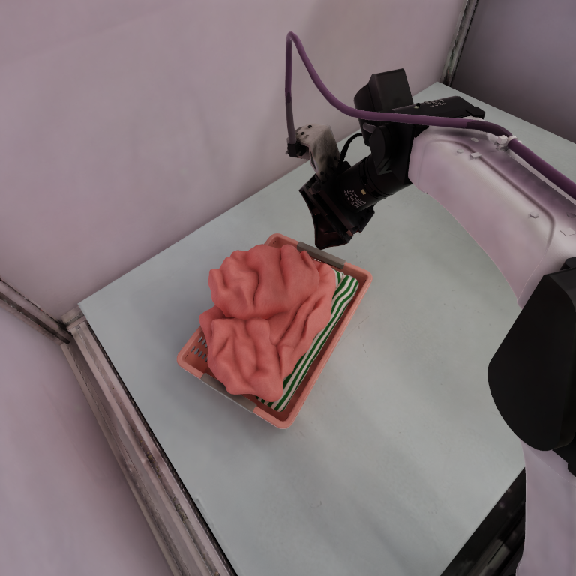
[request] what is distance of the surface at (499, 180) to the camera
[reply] 0.252 m.
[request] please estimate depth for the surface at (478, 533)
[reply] 0.486 m.
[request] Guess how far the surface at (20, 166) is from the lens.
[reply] 0.497 m.
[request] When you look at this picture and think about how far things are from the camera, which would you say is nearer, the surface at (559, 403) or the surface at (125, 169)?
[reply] The surface at (559, 403).
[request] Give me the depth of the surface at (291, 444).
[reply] 0.543 m.
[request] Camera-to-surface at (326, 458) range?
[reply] 0.530 m.
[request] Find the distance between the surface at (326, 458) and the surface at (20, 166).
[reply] 0.599 m.
